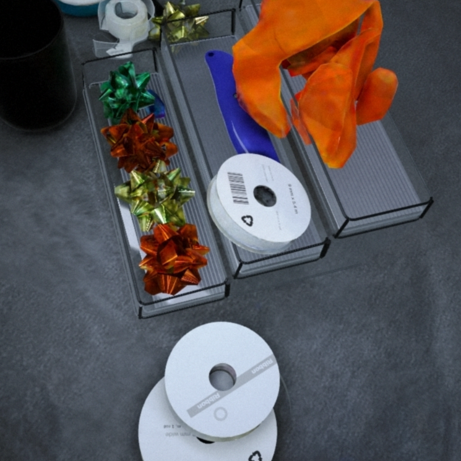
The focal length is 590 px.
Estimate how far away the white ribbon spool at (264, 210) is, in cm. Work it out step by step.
Actual size ≈ 8.0 cm
Opposite edges: (220, 166), (294, 240)
Size in the image = sqrt((294 - 220)^2 + (240 - 166)^2) = 105 px
Distance from the camera = focal length * actual size / size in the image = 590 * 8.0 / 105 = 45.0 cm
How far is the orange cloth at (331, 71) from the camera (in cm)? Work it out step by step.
Actual size ≈ 12.6 cm
Opposite edges: (256, 25), (389, 107)
Size in the image = sqrt((389 - 256)^2 + (107 - 25)^2) = 156 px
Distance from the camera = focal length * actual size / size in the image = 590 * 12.6 / 156 = 47.7 cm
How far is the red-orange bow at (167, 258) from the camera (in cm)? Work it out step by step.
Actual size ≈ 5.1 cm
Opposite edges: (143, 258), (207, 260)
Size in the image = sqrt((207 - 143)^2 + (260 - 258)^2) = 64 px
Distance from the camera = focal length * actual size / size in the image = 590 * 5.1 / 64 = 47.0 cm
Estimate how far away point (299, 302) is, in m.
0.502
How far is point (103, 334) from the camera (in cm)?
47.5
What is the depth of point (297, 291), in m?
0.507
